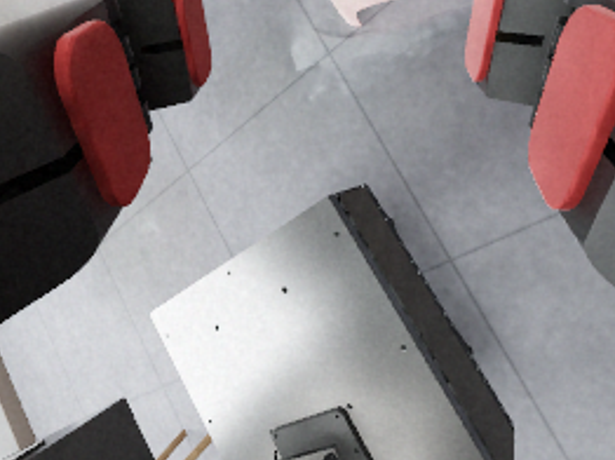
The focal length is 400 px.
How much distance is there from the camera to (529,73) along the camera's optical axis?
11.5 cm

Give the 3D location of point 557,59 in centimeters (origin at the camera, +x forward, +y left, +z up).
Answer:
(7.7, -5.0, 3.5)

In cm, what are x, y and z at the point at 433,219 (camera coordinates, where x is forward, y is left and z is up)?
(96.3, -30.4, 3.7)

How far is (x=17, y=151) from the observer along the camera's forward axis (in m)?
0.059

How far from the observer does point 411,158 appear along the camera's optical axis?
0.953 m

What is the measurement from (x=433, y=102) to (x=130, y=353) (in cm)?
146.0

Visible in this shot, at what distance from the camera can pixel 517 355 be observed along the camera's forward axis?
3.101 ft

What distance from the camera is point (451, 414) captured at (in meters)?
0.610

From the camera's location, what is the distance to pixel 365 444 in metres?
0.693

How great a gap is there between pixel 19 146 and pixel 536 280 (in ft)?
3.283

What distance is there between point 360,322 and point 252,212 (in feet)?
2.132

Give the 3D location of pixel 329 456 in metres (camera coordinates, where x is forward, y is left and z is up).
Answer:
(0.651, -0.036, -0.341)

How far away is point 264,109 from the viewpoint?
1.114 metres

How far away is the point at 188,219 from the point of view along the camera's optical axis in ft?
4.398

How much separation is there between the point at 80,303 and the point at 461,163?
1621 millimetres

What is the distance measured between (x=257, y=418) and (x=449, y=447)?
0.355 m

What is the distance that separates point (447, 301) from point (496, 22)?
95.2cm

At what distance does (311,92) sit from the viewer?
3.400 feet
